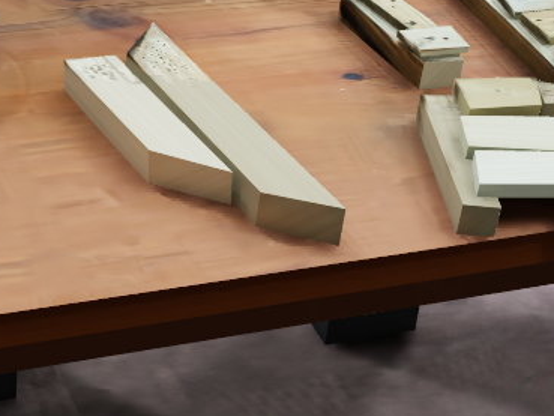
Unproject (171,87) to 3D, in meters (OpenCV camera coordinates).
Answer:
(-0.084, -0.096, 1.386)

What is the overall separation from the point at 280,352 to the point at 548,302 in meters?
0.43

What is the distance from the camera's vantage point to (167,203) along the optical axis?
4.267 ft

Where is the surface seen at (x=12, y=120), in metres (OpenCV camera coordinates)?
(-0.209, -0.069, 1.376)

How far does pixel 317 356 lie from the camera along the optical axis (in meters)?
2.41

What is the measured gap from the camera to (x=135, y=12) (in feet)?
5.08

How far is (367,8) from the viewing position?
1.55 metres

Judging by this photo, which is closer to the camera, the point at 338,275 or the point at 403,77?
the point at 338,275

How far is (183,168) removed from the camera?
1.30 metres

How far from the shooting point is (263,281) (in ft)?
4.09

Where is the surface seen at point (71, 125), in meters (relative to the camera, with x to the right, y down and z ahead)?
(-0.163, -0.066, 1.379)

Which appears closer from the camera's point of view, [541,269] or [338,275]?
[338,275]

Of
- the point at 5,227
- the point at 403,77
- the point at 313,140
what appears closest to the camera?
the point at 5,227

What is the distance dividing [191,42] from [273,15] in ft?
0.32

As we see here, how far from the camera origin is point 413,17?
5.004ft

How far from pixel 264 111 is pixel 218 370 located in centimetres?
98.5

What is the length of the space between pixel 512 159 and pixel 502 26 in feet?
0.89

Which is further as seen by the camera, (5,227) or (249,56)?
(249,56)

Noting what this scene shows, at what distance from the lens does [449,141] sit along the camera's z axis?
1.36 meters

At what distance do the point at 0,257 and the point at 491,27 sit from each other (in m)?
0.57

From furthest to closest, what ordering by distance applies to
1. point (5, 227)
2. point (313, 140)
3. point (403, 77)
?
point (403, 77)
point (313, 140)
point (5, 227)

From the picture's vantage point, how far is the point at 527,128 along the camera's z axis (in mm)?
1370

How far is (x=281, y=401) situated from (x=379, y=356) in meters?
0.18
